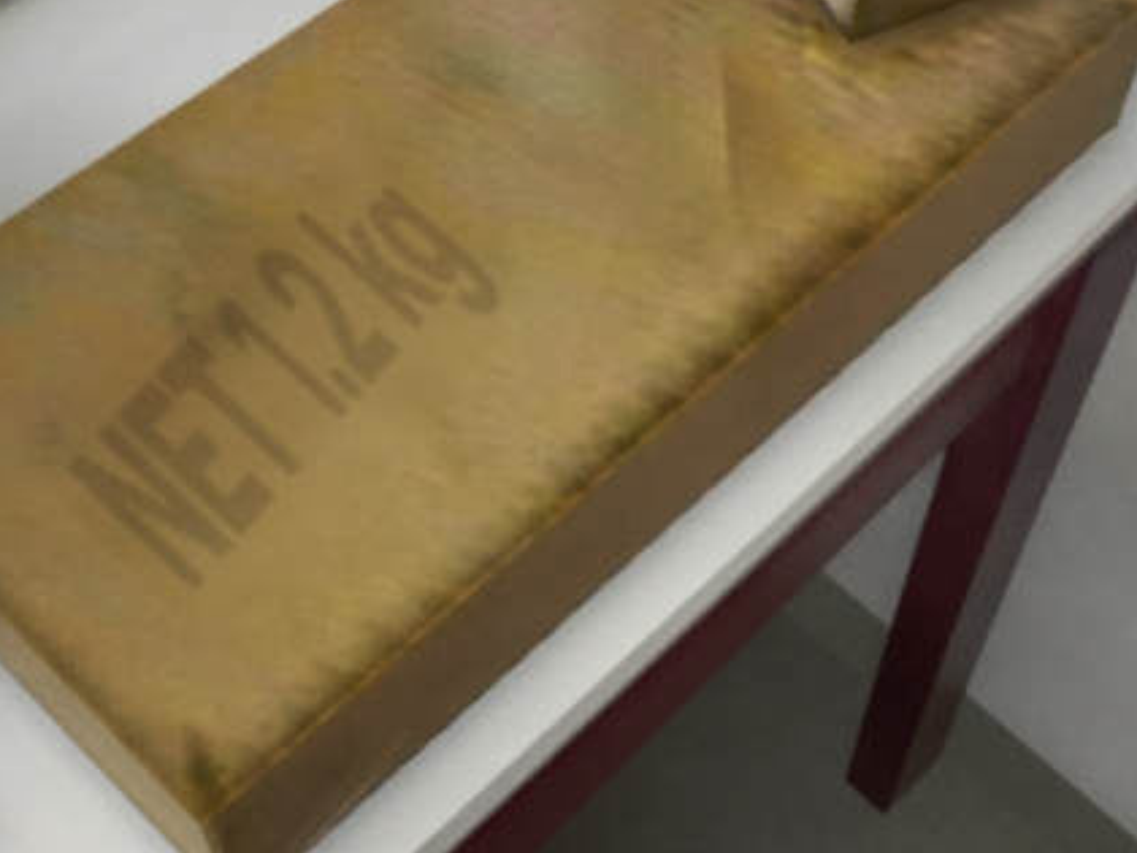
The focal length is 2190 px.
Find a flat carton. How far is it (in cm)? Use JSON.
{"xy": [429, 469], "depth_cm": 65.3}
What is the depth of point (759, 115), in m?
0.731
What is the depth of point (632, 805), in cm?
147.5
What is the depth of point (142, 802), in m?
0.652
